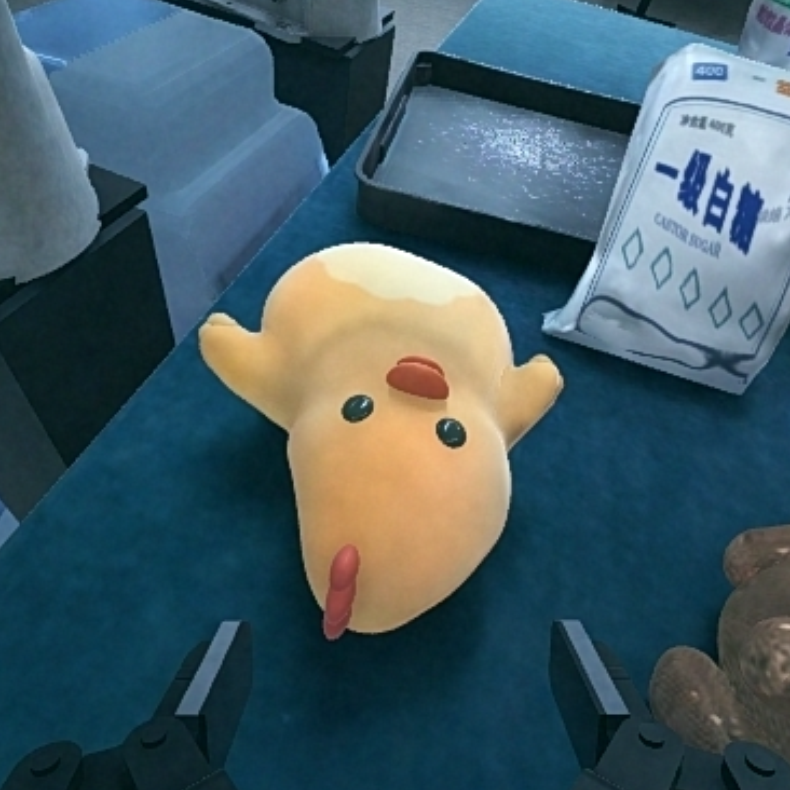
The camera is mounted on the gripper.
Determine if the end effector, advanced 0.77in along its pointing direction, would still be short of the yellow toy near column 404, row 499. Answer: Yes.
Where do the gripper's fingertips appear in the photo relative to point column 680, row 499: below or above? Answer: Below.
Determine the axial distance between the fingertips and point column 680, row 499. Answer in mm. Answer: 150mm.
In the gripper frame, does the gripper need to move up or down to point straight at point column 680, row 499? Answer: Down.
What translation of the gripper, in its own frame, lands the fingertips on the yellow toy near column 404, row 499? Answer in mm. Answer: Right: 2mm / up: 27mm / forward: 38mm.
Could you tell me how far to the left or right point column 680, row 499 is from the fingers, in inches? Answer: Right: 6.3in.
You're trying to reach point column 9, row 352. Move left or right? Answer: Left.
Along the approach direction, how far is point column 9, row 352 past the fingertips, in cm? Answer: 18.5cm.
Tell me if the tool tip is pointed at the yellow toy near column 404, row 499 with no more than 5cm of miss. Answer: Yes.
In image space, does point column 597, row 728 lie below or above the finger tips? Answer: Below.
